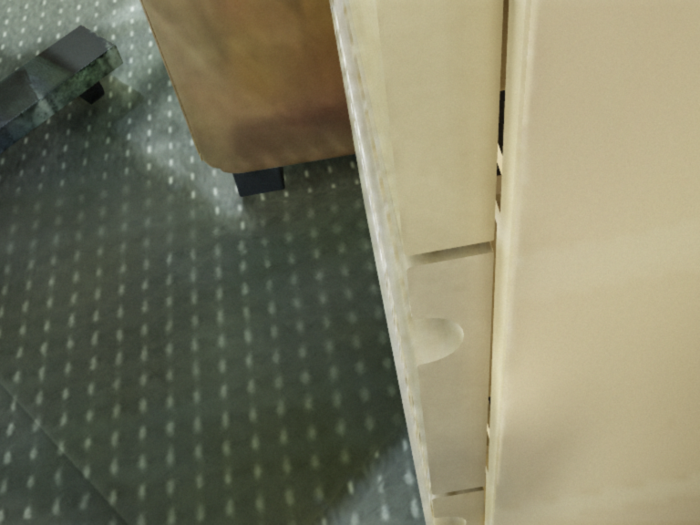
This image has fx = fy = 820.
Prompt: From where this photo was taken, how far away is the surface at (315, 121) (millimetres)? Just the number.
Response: 763

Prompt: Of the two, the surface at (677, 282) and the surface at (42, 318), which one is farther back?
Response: surface at (42, 318)

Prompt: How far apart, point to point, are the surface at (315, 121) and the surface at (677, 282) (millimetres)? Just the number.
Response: 613

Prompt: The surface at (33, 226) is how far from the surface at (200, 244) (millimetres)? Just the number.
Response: 195

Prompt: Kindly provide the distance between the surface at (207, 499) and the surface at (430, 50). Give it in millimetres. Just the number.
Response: 619

